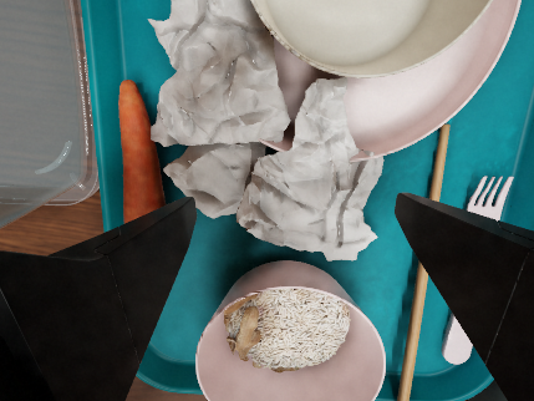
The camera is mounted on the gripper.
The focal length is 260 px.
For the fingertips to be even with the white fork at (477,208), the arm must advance 7 centimetres.
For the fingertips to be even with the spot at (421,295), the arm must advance 5 centimetres.
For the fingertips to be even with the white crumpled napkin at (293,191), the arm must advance 5 centimetres.
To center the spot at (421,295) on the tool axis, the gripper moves 10 centimetres right and 10 centimetres down.
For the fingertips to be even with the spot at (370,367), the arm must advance 2 centimetres.
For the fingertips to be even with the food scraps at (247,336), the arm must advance 4 centimetres.
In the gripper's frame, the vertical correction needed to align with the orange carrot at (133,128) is 2 centimetres up.
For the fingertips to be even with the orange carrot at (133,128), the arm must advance 6 centimetres.
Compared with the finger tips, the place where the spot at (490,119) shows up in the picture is higher.
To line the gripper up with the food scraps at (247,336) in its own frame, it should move 3 centimetres left and 13 centimetres down.
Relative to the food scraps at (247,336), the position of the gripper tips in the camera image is higher.
